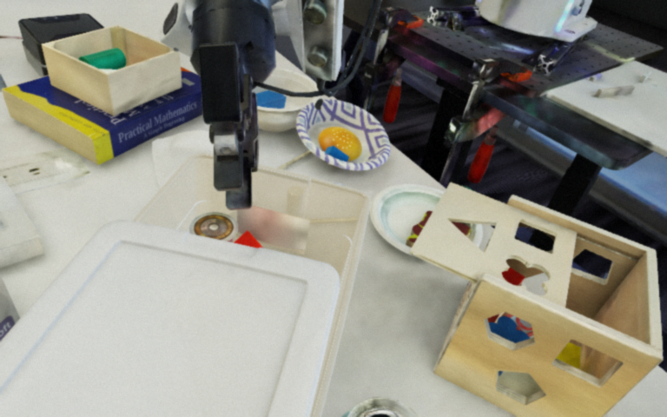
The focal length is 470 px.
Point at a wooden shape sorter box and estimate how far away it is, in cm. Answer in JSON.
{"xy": [624, 346], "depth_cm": 35.1}
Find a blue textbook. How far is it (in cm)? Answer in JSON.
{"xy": [96, 141], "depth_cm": 62.0}
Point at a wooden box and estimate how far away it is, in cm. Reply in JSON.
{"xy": [155, 68], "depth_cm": 68.4}
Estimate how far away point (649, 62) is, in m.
0.856
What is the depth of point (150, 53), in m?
0.742
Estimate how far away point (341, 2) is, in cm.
41.1
